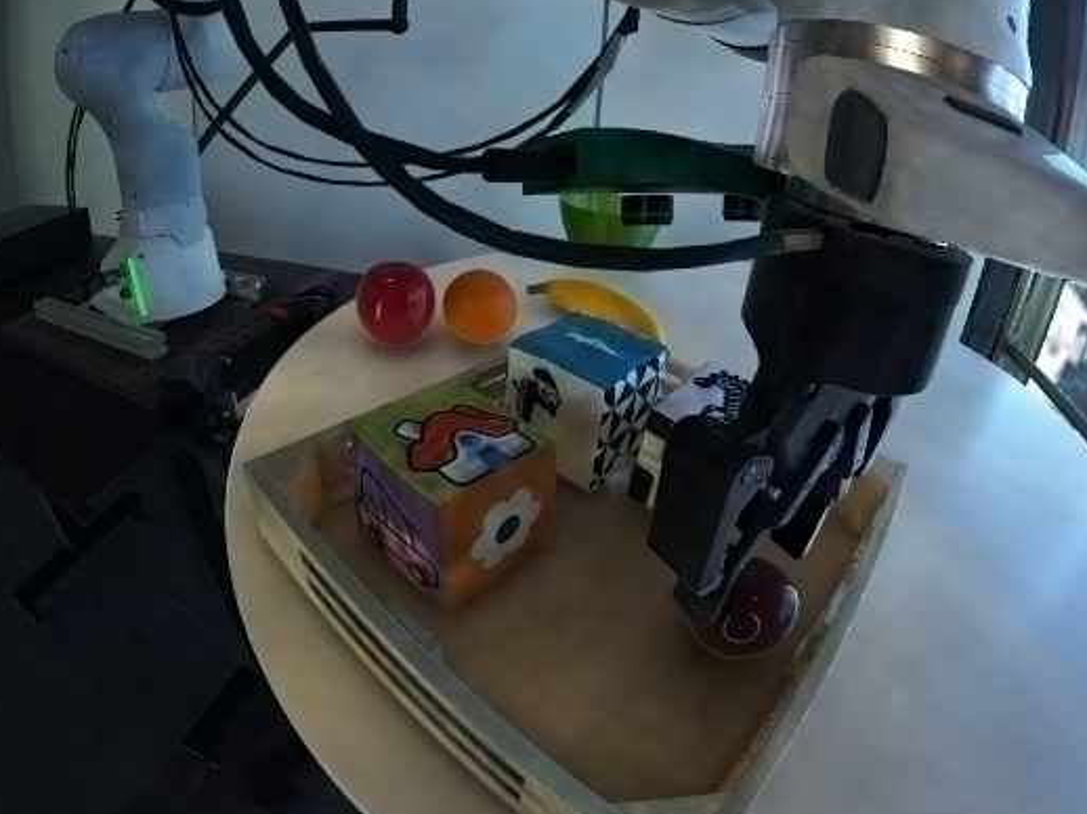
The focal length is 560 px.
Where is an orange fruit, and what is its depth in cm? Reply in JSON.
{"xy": [479, 294], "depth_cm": 50.0}
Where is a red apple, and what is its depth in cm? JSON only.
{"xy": [403, 301], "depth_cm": 48.7}
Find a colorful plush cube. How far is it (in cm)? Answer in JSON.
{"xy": [456, 491], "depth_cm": 23.5}
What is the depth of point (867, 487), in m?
0.311
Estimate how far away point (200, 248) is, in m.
0.629
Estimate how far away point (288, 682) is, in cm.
21.9
